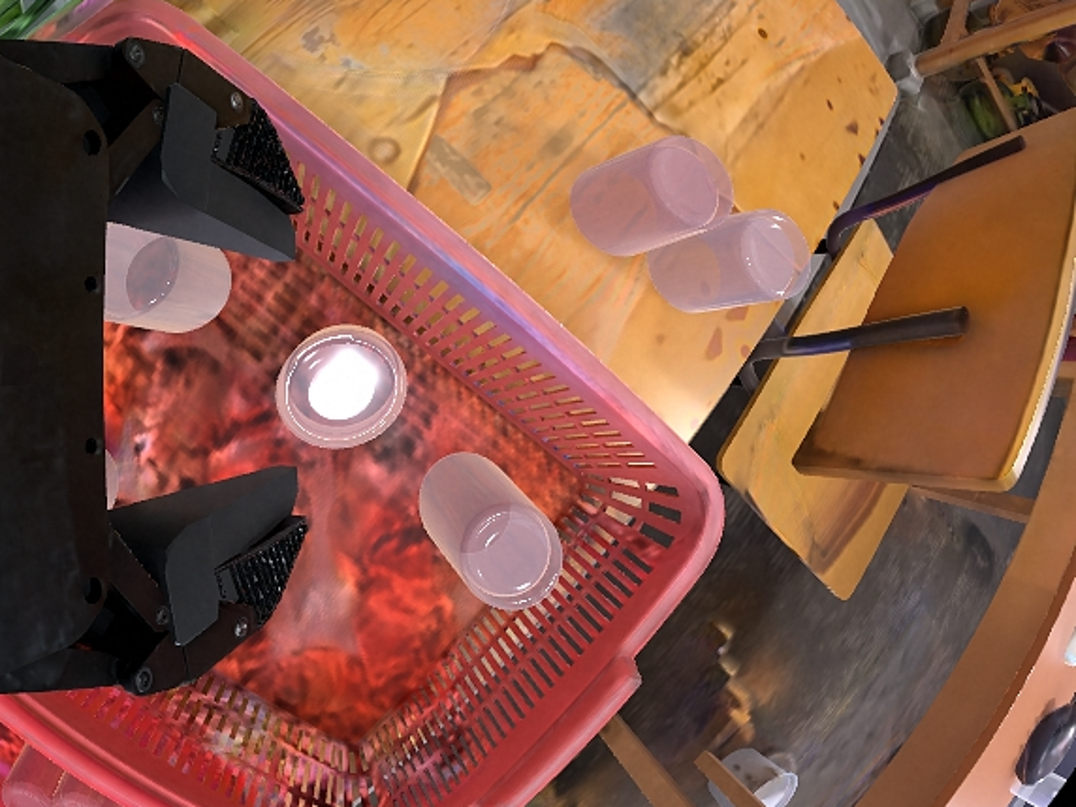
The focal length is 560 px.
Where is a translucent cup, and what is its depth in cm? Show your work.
Location: (358, 369)
Opposite edges: (295, 434), (387, 342)
Apparent span = sqrt((387 - 295)**2 + (434 - 342)**2) = 130 px
Real span ~ 5.3 cm
Distance from the camera = focal length * real span / apparent span = 560 * 5.3 / 130 = 22.8 cm
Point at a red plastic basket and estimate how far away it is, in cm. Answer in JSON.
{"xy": [350, 632], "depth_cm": 31.4}
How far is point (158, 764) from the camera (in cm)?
20.3
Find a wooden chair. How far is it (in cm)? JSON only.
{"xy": [997, 273], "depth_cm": 25.6}
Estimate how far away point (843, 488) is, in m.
0.61
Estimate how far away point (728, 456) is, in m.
0.55
